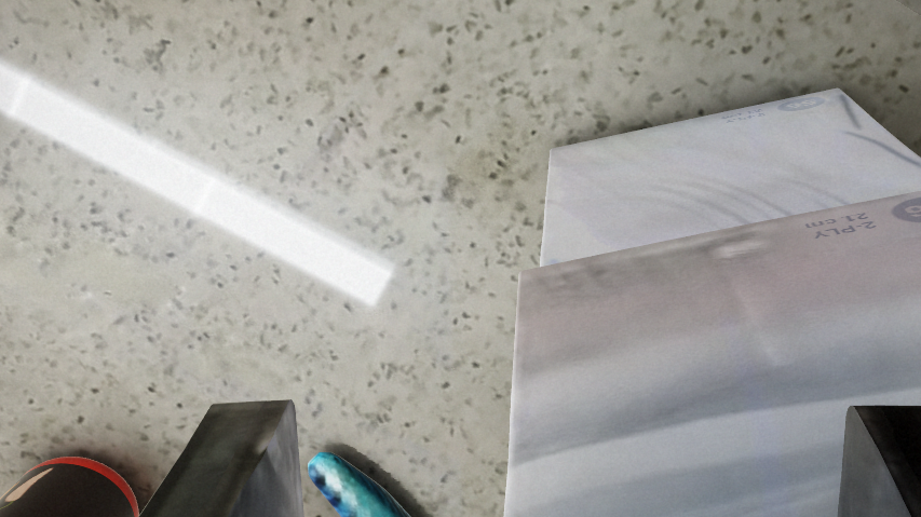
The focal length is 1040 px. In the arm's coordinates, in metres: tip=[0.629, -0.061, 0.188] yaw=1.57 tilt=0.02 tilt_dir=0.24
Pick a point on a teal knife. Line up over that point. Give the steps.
Teal knife: pixel (354, 498)
Where the gripper would land: (563, 42)
Gap right in the image: about -0.082 m
Gap up in the image: about -0.174 m
Image right, in the arm's axes = (cos(yaw), sin(yaw)) = (cos(1.57), sin(1.57)) = (0.001, 1.000)
Image up, in the arm's axes = (-sin(yaw), cos(yaw)) = (-1.000, 0.001)
Move = gap right * image right + gap up * image up = -0.082 * (0.001, 1.000) + (-0.174) * (-1.000, 0.001) = (0.174, -0.082) m
New position = tip + move = (0.629, -0.061) + (0.174, -0.082) = (0.803, -0.143) m
Distance to move = sqrt(0.174^2 + (-0.082)^2) = 0.192 m
Already lined up (within 0.02 m)? 0.192 >= 0.02, so no
